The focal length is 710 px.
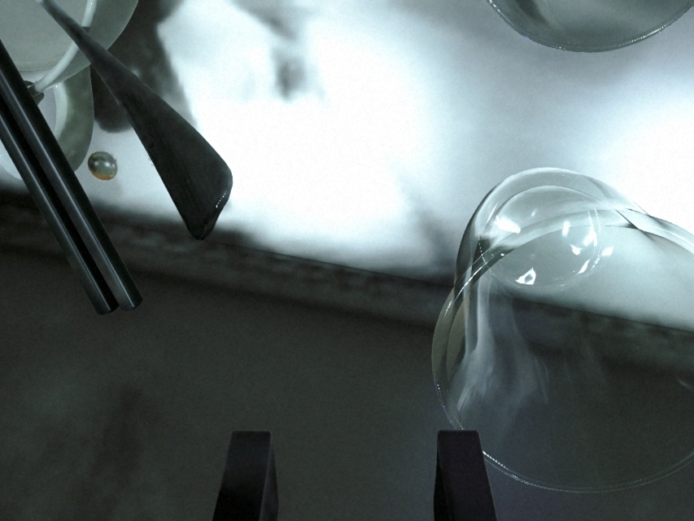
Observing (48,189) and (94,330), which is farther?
(94,330)

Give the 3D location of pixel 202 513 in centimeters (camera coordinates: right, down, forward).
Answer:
(-4.2, 7.3, 20.8)

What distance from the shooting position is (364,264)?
0.32 metres

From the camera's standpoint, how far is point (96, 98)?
307 millimetres

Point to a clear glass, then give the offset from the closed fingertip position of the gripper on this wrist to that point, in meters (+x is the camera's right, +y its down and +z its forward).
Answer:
[642, 317], offset (0.104, -0.017, 0.117)

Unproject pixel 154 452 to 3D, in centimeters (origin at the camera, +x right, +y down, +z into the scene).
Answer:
(-6.1, 6.1, 22.6)

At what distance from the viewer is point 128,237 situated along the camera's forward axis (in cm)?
32.8

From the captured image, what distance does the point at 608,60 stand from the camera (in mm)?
275

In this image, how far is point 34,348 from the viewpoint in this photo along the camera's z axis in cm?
26.3

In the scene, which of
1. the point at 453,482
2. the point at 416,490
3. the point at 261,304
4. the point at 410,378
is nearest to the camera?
the point at 453,482

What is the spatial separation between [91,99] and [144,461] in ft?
0.48

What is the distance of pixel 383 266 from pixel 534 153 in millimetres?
81

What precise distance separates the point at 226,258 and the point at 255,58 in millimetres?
90

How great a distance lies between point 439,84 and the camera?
286 millimetres

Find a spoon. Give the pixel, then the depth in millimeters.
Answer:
(202, 172), 177 millimeters

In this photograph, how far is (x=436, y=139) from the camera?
294 millimetres

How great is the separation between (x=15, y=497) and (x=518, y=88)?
226mm

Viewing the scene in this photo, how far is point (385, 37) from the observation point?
0.28 meters

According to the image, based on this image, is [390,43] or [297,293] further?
[297,293]

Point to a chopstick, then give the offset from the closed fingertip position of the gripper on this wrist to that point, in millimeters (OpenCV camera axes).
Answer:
[4,67], offset (-106, -96, 84)
